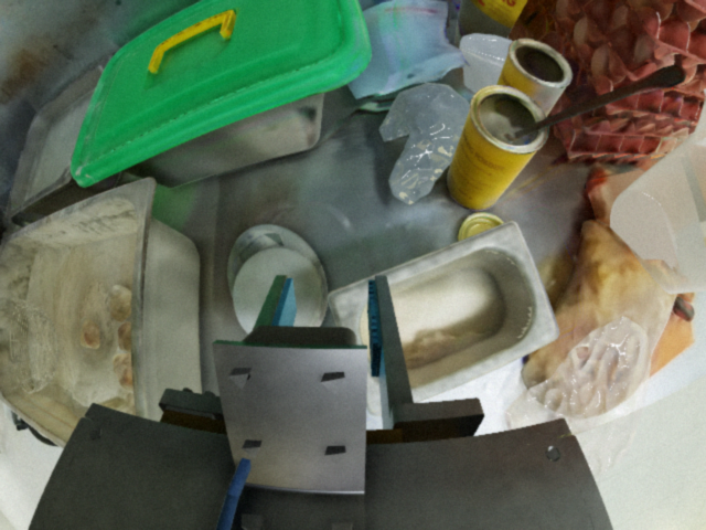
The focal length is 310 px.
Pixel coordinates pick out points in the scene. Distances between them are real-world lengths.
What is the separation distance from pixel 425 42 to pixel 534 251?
27.8cm

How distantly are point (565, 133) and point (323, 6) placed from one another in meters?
0.322

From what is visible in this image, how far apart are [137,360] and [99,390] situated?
23.0 cm

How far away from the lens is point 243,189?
393 millimetres

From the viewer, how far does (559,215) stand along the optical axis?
12.85 inches

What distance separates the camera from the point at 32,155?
0.390 m

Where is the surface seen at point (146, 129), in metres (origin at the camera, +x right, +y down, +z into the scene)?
(-0.229, -0.149, 0.265)

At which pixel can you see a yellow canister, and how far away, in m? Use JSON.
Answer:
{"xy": [510, 108], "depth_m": 0.243}

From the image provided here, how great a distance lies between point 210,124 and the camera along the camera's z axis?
0.841 ft

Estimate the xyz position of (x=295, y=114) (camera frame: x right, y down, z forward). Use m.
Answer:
(-0.064, -0.166, 0.308)

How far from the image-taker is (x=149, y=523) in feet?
0.131

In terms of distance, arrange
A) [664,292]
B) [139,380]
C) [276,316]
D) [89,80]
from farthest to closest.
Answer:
[89,80] > [664,292] > [139,380] > [276,316]

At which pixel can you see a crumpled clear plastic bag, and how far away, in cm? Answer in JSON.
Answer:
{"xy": [426, 110], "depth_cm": 29.2}

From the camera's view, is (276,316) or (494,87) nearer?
(276,316)

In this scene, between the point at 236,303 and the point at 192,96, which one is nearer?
the point at 192,96

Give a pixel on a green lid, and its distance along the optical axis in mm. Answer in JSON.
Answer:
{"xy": [214, 81], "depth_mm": 254}

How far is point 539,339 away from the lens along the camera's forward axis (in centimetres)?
22.1

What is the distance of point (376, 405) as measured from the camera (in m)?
0.232

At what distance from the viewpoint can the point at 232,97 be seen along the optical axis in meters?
0.241

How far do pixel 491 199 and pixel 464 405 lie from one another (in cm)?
28.5
